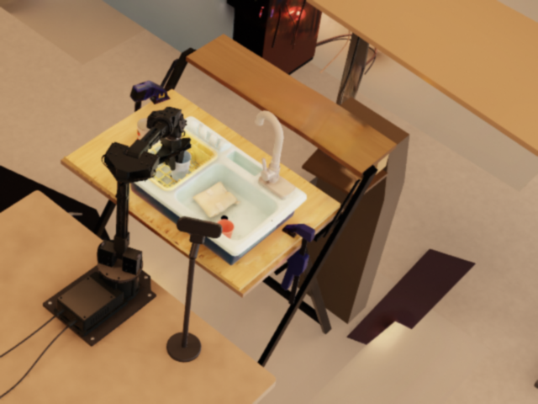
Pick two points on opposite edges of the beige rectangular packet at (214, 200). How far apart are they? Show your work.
True span: about 8.2 cm
Opposite edges: (201, 208), (229, 192)
Span in the image = sqrt((229 - 201)^2 + (208 - 192)^2) = 32 px
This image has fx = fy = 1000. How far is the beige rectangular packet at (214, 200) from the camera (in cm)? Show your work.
Distance = focal length * true span / span in the image = 1000 * 8.2 / 32 = 256.2 cm
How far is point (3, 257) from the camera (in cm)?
229.5
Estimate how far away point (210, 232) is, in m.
1.955
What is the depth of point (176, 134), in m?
2.288
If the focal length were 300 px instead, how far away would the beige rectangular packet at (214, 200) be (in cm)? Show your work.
Distance = focal length * true span / span in the image = 300 * 8.2 / 32 = 76.9 cm
